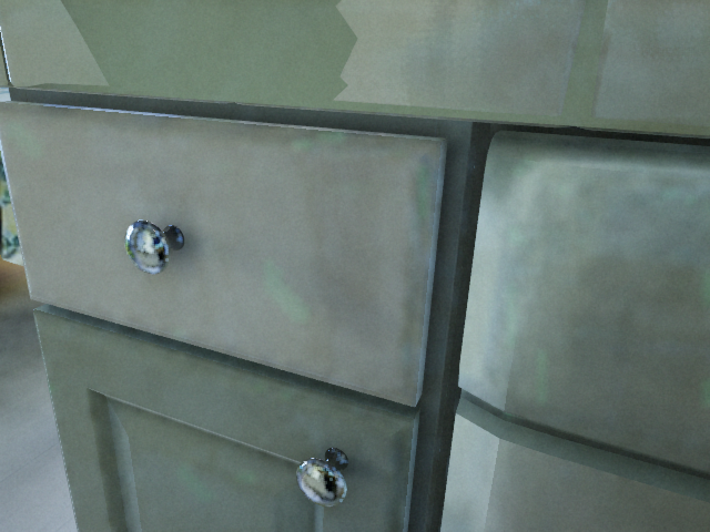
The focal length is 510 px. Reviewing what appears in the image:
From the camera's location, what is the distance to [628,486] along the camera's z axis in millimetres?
226

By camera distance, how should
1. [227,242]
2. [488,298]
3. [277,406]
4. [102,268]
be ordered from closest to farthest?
[488,298]
[227,242]
[277,406]
[102,268]

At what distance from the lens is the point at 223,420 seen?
342 millimetres

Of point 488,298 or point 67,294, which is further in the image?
point 67,294

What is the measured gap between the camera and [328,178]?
0.839 ft

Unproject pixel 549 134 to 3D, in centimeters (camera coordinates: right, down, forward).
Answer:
(8.6, -5.8, 22.5)

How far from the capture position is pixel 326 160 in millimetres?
253

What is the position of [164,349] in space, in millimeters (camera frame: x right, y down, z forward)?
(-131, 57, 350)

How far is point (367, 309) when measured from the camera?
0.888 feet

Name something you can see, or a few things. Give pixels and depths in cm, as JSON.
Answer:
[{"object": "drawer", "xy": [223, 200], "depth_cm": 28.5}]

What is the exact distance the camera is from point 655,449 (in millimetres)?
210

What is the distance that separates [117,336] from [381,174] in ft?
0.78

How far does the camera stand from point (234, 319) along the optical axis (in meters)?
0.31

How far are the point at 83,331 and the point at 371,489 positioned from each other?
9.33 inches

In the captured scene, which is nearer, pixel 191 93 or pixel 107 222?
pixel 191 93

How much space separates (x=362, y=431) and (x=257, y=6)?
22.9cm

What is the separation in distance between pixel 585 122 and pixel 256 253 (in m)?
0.18

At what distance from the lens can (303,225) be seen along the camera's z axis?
0.886 ft
